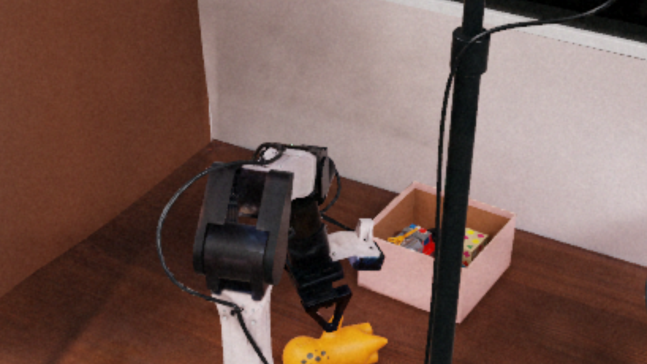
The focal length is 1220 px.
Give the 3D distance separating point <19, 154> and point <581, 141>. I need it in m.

About 0.88 meters.

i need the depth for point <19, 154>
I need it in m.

About 1.77 meters.

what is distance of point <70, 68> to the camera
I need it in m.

About 1.83 meters.

